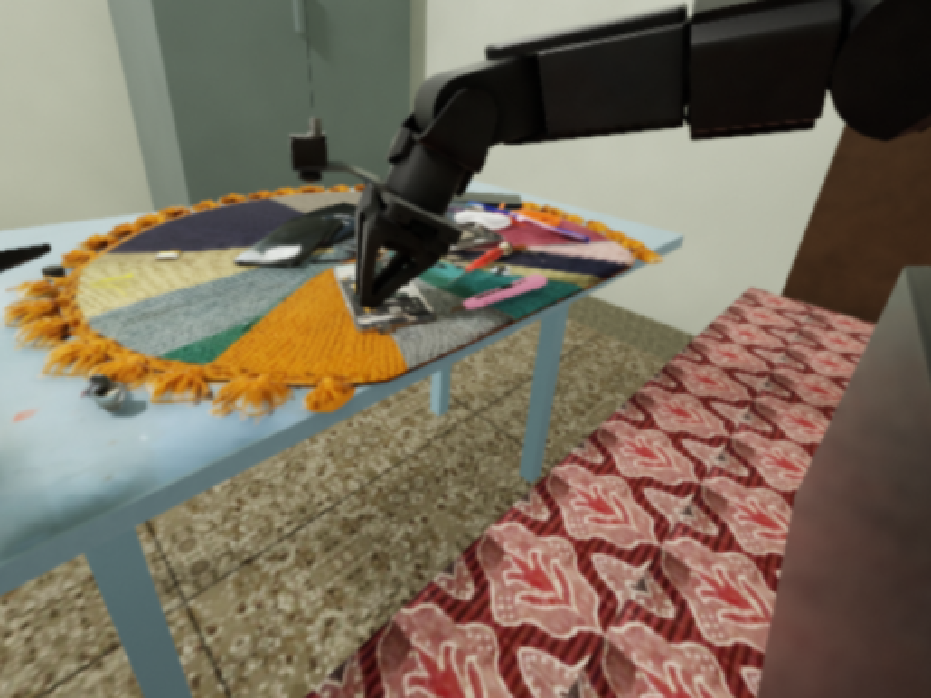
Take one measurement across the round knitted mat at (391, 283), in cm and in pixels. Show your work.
Physical size ≈ 65.1 cm
Edges: (12, 348), (641, 241)
Size in pixels = √((641 - 12)² + (348 - 241)²) = 638 px
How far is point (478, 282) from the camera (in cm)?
48.6
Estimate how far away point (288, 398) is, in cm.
30.0
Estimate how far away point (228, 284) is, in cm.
44.0
